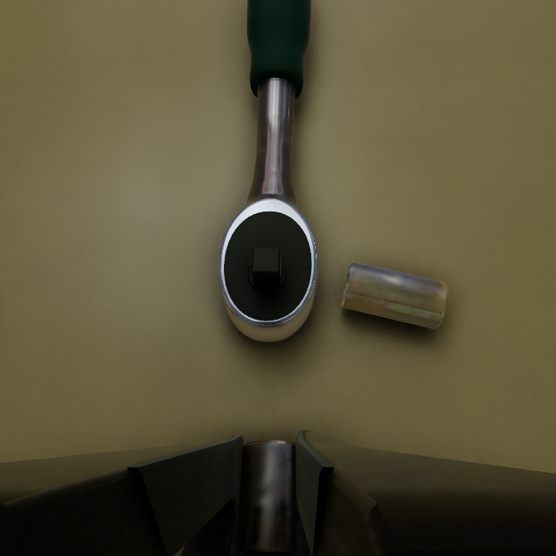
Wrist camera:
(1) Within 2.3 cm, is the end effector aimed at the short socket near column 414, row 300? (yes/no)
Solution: no
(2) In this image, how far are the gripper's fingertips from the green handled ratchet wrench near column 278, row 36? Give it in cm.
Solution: My estimate: 12.5 cm.
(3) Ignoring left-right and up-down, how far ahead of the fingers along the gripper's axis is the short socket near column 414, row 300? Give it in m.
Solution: Something like 0.013 m.
